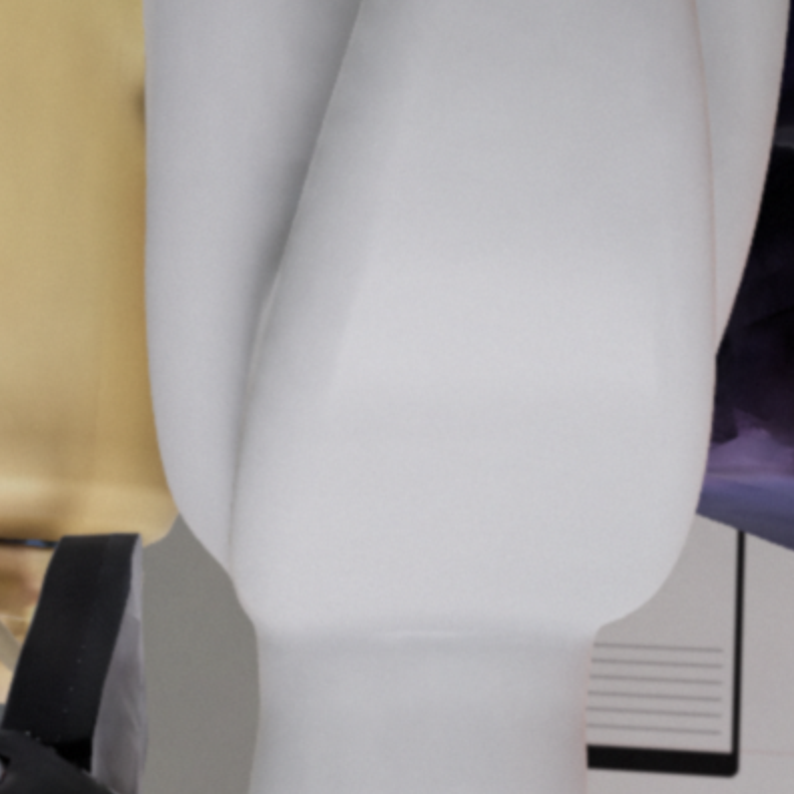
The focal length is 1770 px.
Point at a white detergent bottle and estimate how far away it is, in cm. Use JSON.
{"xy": [520, 131], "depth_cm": 21.6}
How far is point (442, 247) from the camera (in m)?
0.22
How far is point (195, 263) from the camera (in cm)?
27.8
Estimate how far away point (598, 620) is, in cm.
27.6
